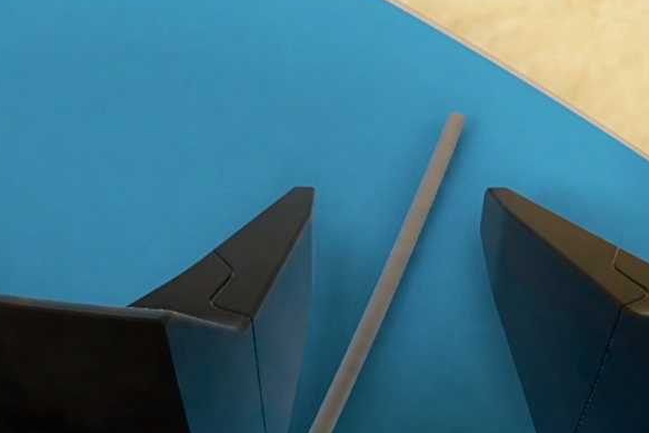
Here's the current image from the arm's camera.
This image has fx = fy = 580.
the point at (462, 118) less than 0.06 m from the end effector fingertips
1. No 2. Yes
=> 2
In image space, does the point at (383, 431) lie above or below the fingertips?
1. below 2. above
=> 1
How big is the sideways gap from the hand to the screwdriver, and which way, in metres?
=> 0.001 m to the right.
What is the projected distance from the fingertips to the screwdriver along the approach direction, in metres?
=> 0.006 m.
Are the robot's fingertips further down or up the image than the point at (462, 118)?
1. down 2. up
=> 1
